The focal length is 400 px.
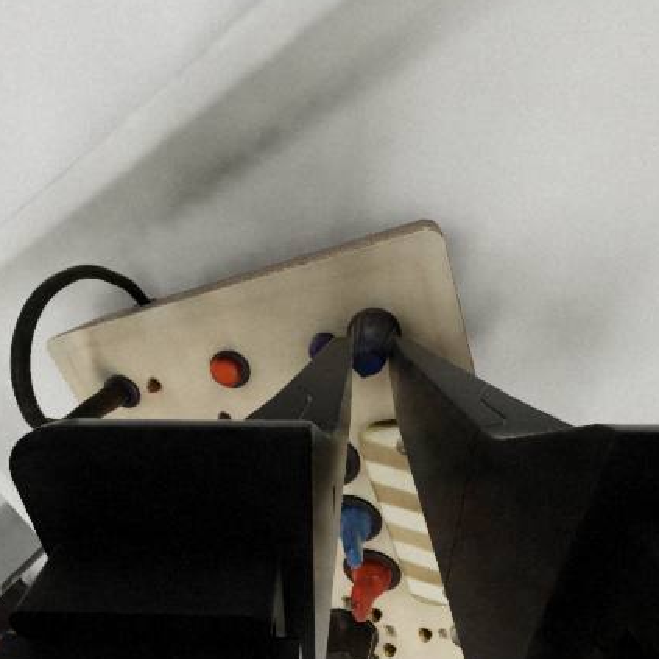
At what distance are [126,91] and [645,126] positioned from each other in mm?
168

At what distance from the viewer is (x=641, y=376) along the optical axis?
0.14m

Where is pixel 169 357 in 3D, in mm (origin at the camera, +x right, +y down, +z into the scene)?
(-57, 10, 140)

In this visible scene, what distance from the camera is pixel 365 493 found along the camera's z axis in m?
0.14

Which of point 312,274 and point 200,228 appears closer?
point 312,274

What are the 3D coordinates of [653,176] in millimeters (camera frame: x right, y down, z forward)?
(92, -43, 117)

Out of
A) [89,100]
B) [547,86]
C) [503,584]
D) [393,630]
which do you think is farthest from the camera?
[393,630]

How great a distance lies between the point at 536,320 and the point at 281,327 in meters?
0.09

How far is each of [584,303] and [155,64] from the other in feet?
0.55

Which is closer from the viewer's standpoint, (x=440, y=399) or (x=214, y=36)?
(x=440, y=399)

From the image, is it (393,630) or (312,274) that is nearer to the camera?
(312,274)

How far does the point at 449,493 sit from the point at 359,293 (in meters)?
0.06

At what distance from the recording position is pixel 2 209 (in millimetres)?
179

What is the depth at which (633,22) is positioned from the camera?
106 millimetres

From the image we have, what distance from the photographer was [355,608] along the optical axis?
0.14m

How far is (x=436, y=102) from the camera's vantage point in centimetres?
12.2

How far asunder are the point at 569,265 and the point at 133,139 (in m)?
0.14

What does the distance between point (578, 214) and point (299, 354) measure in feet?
0.31

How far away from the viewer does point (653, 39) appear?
0.11 metres

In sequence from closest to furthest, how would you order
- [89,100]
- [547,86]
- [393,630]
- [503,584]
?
[503,584], [547,86], [89,100], [393,630]

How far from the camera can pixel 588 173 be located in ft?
0.40

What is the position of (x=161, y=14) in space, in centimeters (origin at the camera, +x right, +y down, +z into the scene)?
(-5.7, -10.6, 13.3)

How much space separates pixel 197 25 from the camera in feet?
0.43
